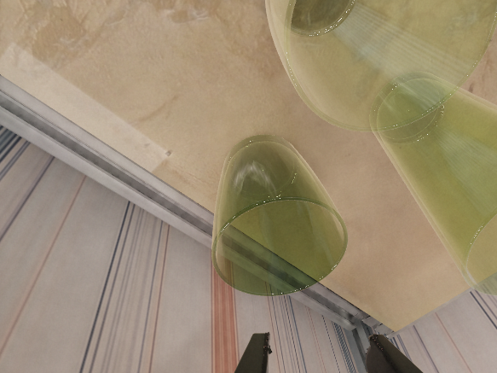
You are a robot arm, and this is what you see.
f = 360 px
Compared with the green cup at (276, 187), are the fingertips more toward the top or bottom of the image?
bottom
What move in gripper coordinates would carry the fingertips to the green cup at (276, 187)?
1.3 centimetres left, 1.7 centimetres up, 9.3 centimetres forward
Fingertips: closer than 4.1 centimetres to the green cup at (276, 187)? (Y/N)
N
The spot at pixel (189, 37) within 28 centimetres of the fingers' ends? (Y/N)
Y
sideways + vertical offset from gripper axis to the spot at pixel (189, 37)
6.7 centimetres left, 9.6 centimetres up
